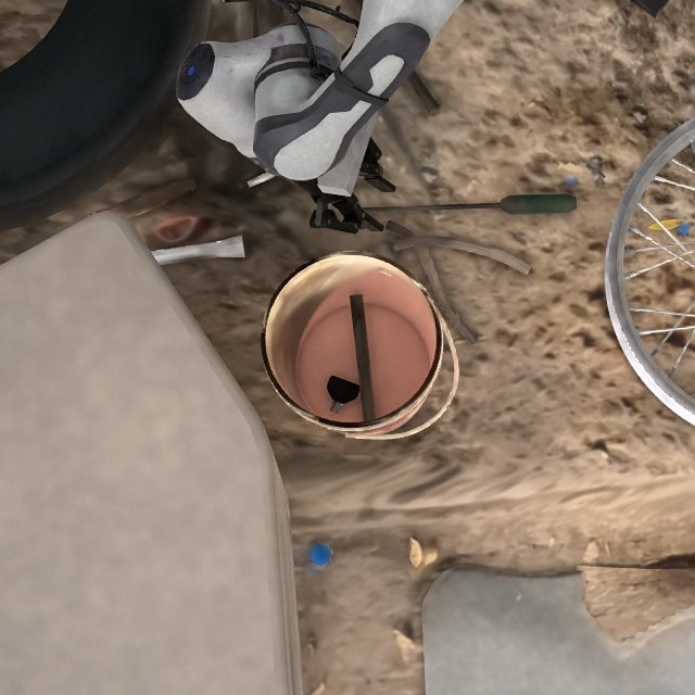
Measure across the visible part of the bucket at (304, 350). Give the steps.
True size ≈ 20.8 cm
Opposite edges: (279, 394), (435, 306)
Size in the image = √((435 − 279)² + (394 − 306)²) = 179 px
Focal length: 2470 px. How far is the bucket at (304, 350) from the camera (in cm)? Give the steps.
Depth = focal length × true size ÷ size in the image = 2470 × 20.8 ÷ 179 = 287.0 cm
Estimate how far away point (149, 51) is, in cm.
291.9
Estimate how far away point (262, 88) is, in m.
2.684
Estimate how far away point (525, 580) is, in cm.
312.4
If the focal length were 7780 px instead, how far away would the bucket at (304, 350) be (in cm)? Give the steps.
Depth = focal length × true size ÷ size in the image = 7780 × 20.8 ÷ 179 = 904.0 cm
